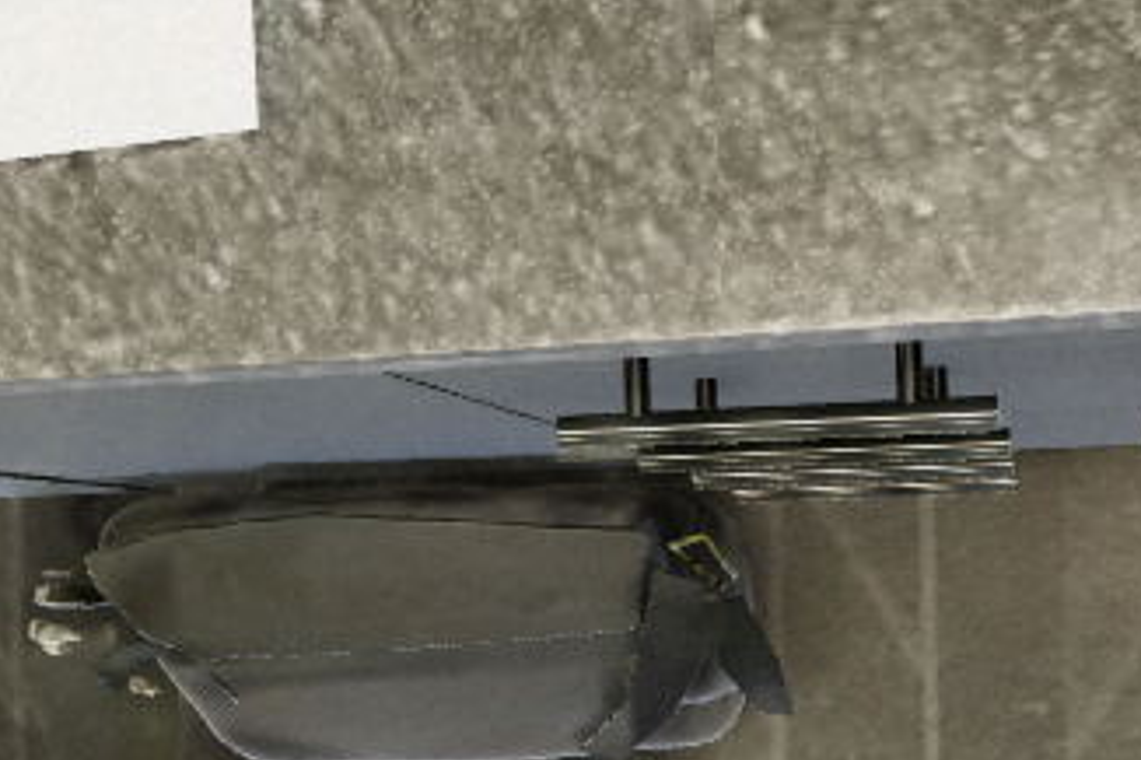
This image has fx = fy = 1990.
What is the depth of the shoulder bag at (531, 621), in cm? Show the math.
Real size ≈ 41.8 cm
Endpoints: (137, 629), (755, 617)
Size in pixels = √((755 − 137)² + (629 − 617)²) = 618 px
Distance from the camera = focal length × real size / size in pixels = 1990 × 41.8 / 618 = 134.6 cm
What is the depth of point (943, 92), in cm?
57.0
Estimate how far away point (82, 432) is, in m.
1.011
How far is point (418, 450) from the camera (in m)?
1.182
